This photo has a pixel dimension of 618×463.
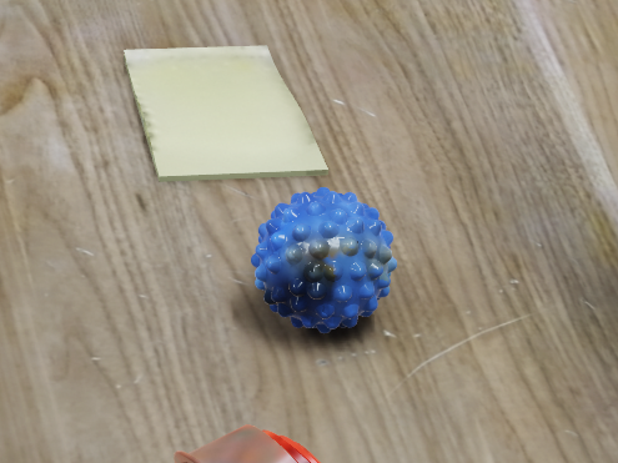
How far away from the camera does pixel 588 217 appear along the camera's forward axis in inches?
66.99

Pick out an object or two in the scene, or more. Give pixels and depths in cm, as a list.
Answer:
- blue spiky ball (320, 277): 157.2 cm

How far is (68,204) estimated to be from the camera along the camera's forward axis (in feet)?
5.518

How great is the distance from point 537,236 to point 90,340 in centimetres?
22.4

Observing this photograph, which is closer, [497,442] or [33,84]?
[497,442]

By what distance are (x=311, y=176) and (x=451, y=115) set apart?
0.092m

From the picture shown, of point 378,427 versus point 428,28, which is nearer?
point 378,427

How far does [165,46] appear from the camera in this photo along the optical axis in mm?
1807

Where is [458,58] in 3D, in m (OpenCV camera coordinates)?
(0.074, -0.086, 1.817)

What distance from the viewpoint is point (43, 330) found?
5.237ft

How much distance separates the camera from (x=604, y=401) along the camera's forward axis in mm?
1579

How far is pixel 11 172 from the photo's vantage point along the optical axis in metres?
1.701

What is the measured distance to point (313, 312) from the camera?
1.584 meters

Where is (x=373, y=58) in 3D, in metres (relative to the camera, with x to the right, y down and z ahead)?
(0.032, -0.085, 1.811)

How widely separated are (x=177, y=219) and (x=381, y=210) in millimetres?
95

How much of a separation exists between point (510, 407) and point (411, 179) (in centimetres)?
18.3

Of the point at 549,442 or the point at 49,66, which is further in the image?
the point at 49,66

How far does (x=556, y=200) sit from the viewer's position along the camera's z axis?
171.2 cm
